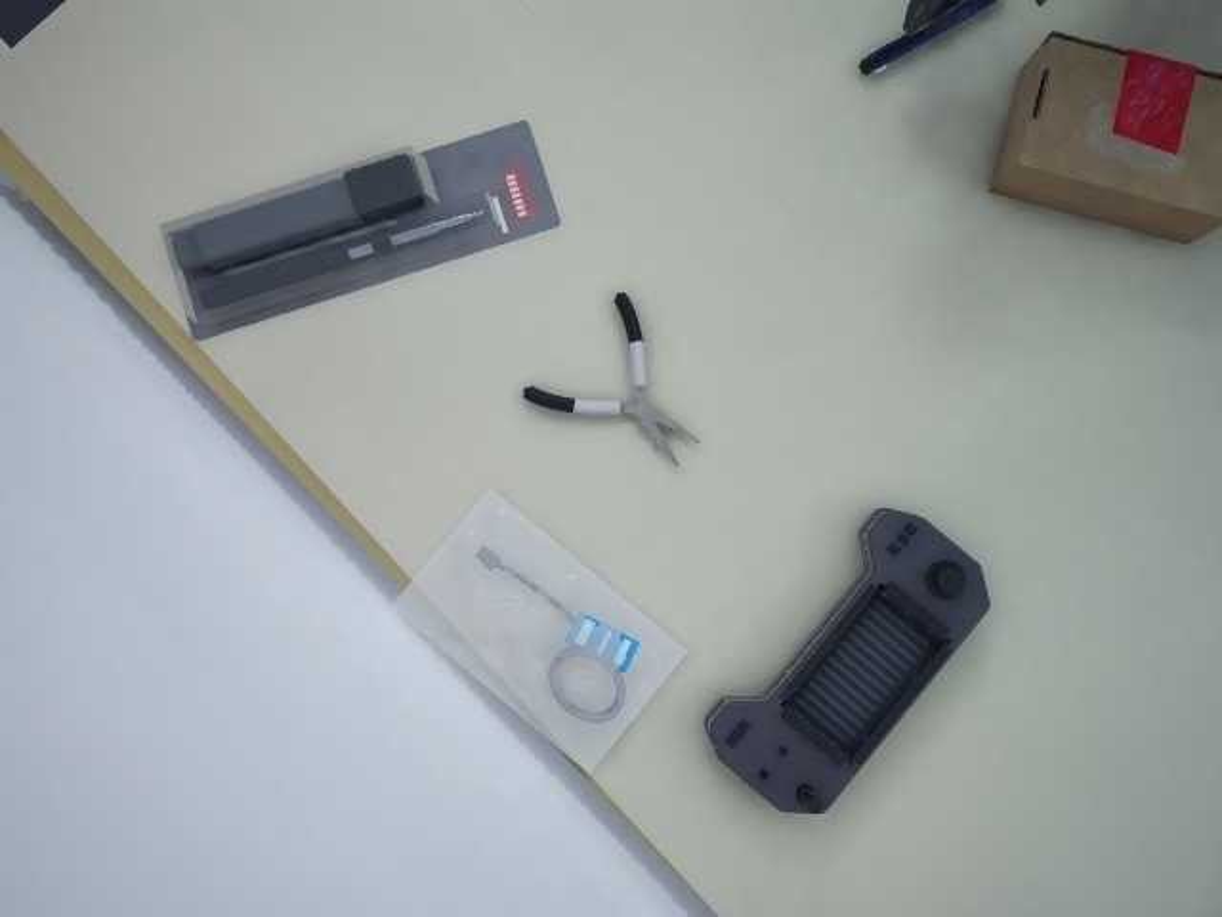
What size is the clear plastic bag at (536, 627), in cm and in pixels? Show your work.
Real size: about 18.4 cm
Opposite edges: (439, 546), (638, 712)
Apparent size = sqrt((638 - 439)^2 + (712 - 546)^2) = 259 px
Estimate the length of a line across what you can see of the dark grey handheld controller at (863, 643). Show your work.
Real size: about 21.7 cm
Opposite edges: (747, 784), (950, 539)
Apparent size = sqrt((950 - 747)^2 + (784 - 539)^2) = 318 px
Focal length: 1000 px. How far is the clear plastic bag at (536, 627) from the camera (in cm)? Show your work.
Depth = focal length * real size / apparent size = 1000 * 18.4 / 259 = 71.0 cm
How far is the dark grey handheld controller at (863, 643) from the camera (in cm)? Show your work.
Depth = focal length * real size / apparent size = 1000 * 21.7 / 318 = 68.2 cm
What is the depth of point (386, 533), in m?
0.72
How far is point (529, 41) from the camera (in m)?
0.75
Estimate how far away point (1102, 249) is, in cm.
73.8
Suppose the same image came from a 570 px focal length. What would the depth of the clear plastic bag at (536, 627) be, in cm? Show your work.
Depth = focal length * real size / apparent size = 570 * 18.4 / 259 = 40.5 cm
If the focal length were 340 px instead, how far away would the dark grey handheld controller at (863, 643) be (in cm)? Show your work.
Depth = focal length * real size / apparent size = 340 * 21.7 / 318 = 23.2 cm
